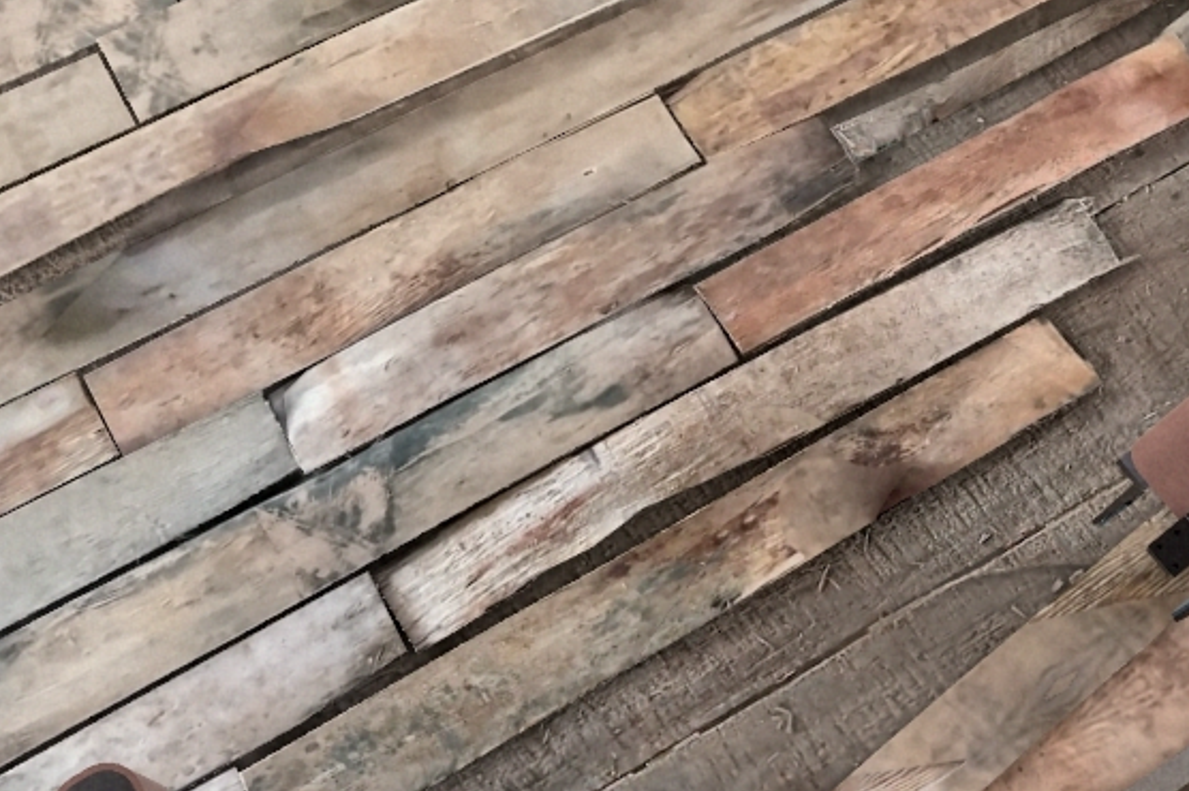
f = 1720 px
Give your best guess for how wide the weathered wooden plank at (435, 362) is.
0.3 ft
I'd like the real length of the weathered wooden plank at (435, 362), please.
1.7 ft
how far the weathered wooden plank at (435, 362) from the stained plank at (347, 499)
0.4 ft
